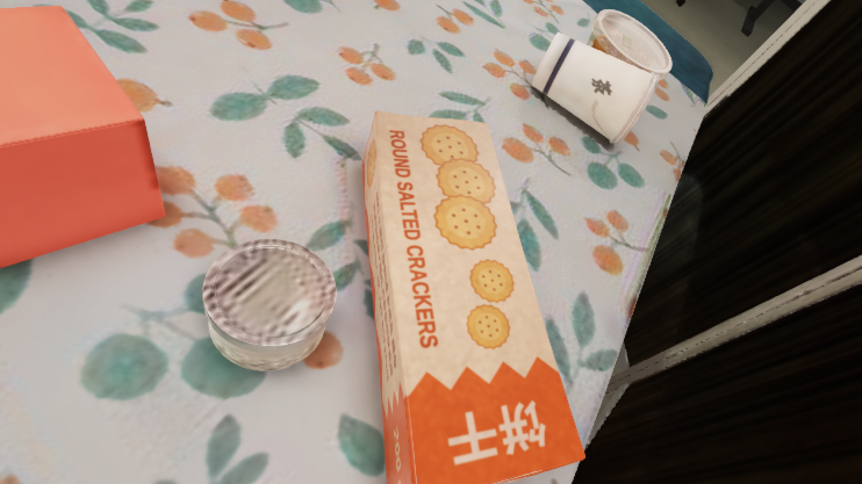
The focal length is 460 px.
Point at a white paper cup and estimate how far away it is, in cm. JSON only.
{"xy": [607, 101], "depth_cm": 42.0}
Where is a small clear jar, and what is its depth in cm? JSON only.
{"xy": [273, 365], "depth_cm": 21.9}
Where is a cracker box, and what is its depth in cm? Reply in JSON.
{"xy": [439, 338], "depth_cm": 21.7}
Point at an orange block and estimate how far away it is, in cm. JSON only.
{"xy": [23, 134], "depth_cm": 16.7}
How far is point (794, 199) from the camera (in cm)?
84.1
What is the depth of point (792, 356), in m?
0.680
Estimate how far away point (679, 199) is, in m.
1.105
